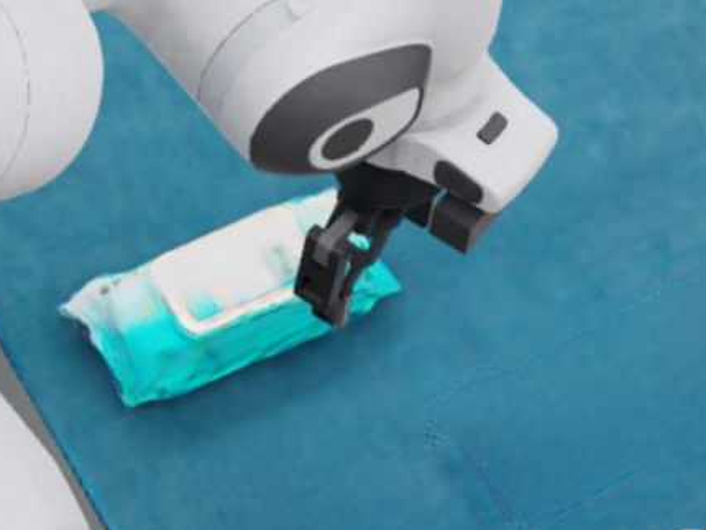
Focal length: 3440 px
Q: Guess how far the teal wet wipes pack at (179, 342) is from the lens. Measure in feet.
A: 7.4
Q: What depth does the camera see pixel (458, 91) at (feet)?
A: 6.2
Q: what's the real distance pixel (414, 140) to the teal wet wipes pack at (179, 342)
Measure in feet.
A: 1.4
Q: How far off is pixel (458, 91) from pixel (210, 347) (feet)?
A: 1.5
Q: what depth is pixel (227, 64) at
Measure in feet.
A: 5.9
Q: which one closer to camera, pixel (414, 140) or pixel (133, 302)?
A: pixel (414, 140)
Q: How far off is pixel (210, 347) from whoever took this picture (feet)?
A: 7.4
